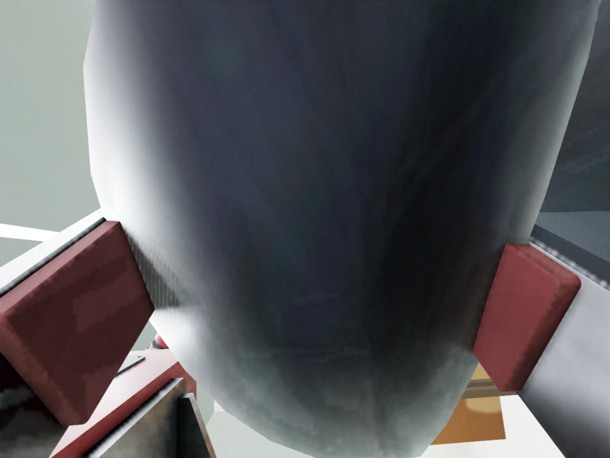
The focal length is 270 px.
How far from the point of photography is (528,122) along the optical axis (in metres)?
0.033

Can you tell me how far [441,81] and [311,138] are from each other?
0.056 ft

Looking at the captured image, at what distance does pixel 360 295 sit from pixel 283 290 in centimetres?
1.5

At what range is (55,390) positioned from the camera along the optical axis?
37 millimetres

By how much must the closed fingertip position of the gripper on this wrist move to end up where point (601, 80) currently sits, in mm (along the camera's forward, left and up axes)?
(43, -133, 64)

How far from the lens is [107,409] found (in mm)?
233

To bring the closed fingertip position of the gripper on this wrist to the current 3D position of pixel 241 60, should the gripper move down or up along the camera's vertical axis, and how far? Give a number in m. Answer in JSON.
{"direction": "up", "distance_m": 0.021}

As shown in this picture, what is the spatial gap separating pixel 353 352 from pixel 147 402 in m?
0.316

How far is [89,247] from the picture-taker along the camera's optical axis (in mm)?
44

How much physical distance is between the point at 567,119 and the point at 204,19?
0.151 ft

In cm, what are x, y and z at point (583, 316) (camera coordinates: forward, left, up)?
(3.3, -3.4, -1.1)

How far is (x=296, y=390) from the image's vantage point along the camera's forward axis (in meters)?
0.064

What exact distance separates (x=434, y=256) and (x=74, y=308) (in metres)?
0.057

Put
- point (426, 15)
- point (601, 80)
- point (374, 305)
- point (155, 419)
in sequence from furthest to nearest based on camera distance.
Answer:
point (155, 419), point (601, 80), point (374, 305), point (426, 15)

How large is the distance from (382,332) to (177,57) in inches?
2.22

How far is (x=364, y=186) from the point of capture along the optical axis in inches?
1.58

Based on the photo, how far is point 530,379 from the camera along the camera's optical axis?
41 mm

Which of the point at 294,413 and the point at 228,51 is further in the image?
the point at 294,413

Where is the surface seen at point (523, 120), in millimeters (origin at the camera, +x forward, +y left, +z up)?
(33, -27, 13)

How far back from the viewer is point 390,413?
0.198 feet

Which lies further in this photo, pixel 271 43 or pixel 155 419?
pixel 155 419

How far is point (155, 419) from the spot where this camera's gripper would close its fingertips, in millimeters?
309

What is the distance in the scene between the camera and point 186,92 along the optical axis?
38mm

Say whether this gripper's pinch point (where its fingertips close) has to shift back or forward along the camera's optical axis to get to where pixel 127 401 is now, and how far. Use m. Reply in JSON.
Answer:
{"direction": "forward", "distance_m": 0.177}

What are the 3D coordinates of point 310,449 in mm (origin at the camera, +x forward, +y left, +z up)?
(72, -1, -59)

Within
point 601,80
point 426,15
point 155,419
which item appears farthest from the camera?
point 155,419

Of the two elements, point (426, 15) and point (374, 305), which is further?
point (374, 305)
